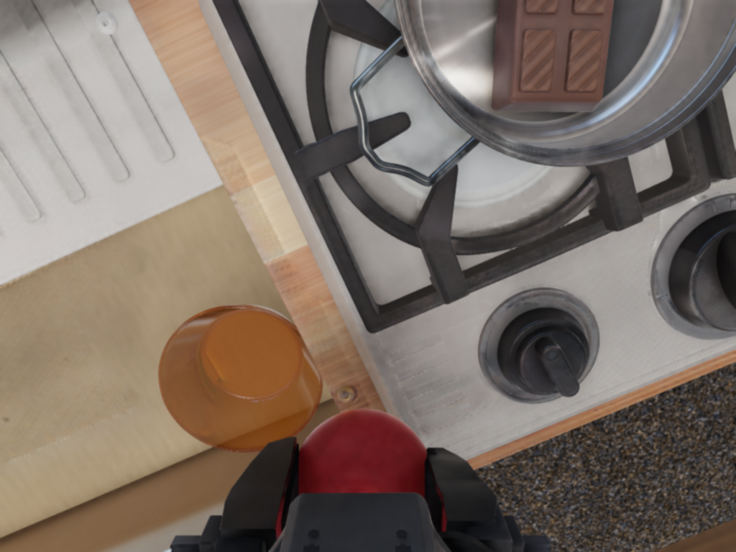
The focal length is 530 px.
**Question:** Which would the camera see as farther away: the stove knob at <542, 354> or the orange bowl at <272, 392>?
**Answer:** the orange bowl

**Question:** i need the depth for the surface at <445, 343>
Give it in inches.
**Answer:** 8.3 in

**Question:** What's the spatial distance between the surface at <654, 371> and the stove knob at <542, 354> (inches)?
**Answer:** 2.5 in

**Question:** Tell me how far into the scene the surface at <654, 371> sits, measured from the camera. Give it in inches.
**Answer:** 8.6 in

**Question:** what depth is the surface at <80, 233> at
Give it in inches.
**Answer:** 7.9 in

